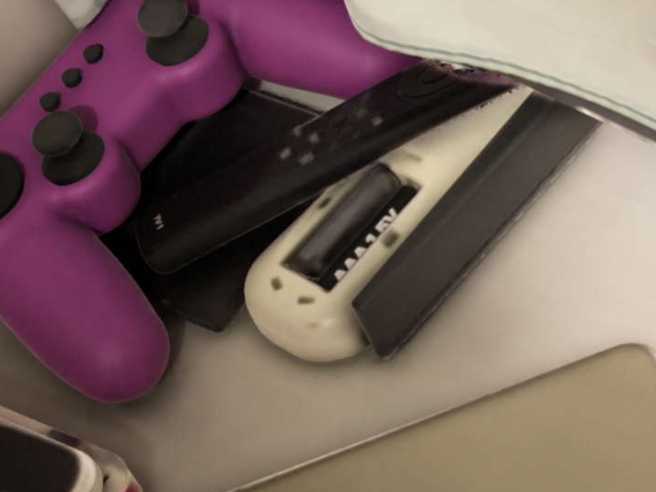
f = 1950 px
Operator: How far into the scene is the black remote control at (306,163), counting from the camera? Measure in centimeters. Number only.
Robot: 60.0
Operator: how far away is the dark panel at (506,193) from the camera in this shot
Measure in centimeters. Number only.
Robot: 59.2
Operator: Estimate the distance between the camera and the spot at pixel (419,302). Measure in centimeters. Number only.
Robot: 58.3
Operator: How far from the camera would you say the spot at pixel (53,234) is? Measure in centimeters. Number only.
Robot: 60.0
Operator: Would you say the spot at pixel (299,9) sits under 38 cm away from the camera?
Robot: no
